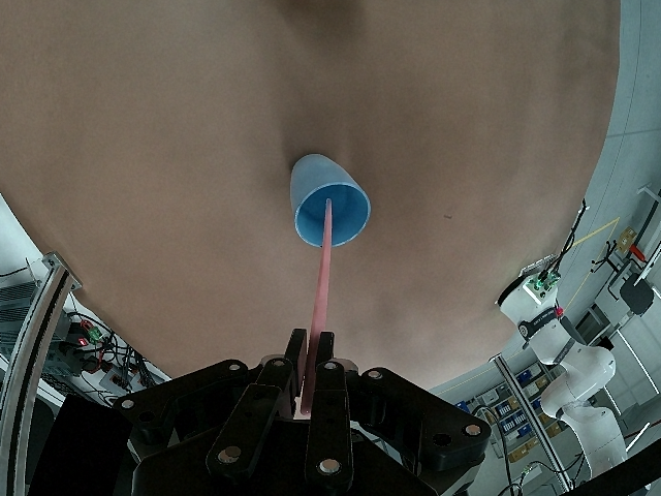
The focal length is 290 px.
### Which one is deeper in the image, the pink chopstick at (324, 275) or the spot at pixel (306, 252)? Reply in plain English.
My answer is the spot at pixel (306, 252).

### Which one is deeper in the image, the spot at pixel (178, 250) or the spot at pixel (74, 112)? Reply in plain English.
My answer is the spot at pixel (178, 250).

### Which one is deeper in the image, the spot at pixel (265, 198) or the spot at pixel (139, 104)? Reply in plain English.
My answer is the spot at pixel (265, 198).

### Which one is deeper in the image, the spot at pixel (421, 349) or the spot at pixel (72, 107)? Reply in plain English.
My answer is the spot at pixel (421, 349).

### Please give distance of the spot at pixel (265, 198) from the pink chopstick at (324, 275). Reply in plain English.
About 0.212 meters, straight-line.

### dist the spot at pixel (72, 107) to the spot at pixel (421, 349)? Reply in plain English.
I get 0.976 meters.

